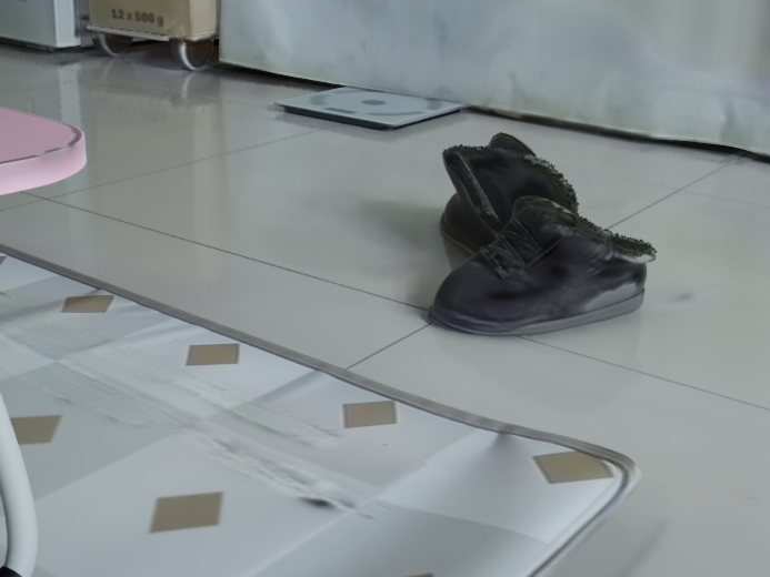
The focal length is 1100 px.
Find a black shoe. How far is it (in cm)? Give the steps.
Position in the image: (573, 281)
Edges: (475, 253), (616, 317)
Span in pixels = √((616 - 475)² + (317 - 253)²) = 155 px
Actual span ≈ 15.1 cm
Distance from the camera = focal length · actual span / span in pixels = 1100 · 15.1 / 155 = 107.2 cm
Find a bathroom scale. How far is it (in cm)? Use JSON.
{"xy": [325, 104], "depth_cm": 192.2}
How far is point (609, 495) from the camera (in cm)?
71.7
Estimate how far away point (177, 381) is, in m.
0.894
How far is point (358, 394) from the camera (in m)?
0.885
